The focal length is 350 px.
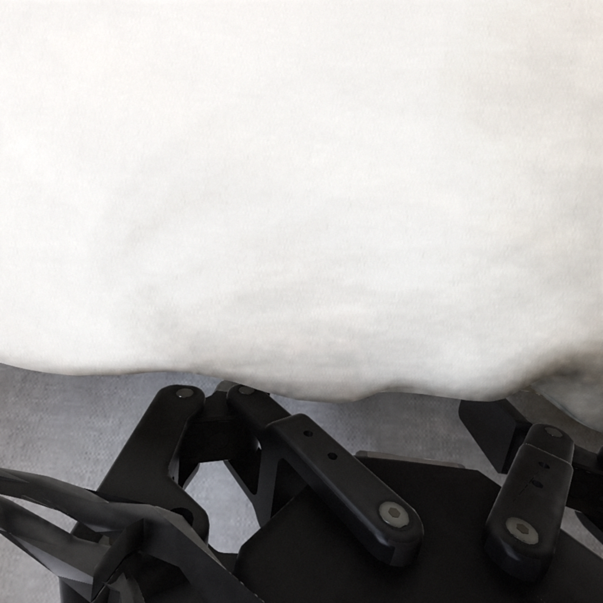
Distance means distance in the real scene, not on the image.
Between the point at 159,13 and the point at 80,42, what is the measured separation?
2.0cm

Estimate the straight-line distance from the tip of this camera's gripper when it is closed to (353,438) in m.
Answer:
0.038

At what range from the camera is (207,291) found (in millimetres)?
84

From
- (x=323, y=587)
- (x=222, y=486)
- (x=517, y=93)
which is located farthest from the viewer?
(x=222, y=486)

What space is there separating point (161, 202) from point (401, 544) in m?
0.086

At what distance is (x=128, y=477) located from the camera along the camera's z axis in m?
0.072

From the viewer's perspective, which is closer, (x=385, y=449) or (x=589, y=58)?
(x=589, y=58)

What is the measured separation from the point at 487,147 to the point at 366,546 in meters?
0.088

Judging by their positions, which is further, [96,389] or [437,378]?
[96,389]

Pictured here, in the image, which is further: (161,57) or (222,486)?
(222,486)

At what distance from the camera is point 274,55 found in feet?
0.269

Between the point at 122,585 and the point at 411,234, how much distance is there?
0.255 ft

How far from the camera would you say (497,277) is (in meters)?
0.081

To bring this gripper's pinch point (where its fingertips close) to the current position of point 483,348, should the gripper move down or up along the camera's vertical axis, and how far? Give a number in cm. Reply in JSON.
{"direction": "up", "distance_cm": 2.1}

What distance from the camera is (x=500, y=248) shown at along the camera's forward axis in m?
0.080

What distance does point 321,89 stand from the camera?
0.082 meters

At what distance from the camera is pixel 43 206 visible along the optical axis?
8.2cm

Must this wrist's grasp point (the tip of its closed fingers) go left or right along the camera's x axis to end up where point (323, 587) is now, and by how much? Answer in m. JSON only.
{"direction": "left", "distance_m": 0.028}

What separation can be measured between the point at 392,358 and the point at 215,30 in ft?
0.297

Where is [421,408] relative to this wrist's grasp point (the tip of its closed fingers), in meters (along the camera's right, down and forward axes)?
(0.031, 0.024, 0.012)

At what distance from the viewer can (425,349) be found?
0.088 meters

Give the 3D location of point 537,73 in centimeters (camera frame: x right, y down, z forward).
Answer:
(5.5, -5.3, 8.1)

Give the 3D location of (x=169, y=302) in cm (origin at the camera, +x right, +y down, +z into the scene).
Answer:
(-3.2, 0.0, 8.4)

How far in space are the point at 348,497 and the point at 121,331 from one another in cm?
6.4

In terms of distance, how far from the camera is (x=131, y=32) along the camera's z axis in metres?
0.081

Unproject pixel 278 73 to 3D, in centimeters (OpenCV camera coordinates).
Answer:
(-0.5, -5.4, 8.2)

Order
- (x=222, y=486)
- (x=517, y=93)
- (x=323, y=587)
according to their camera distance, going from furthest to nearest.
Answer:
(x=222, y=486), (x=517, y=93), (x=323, y=587)
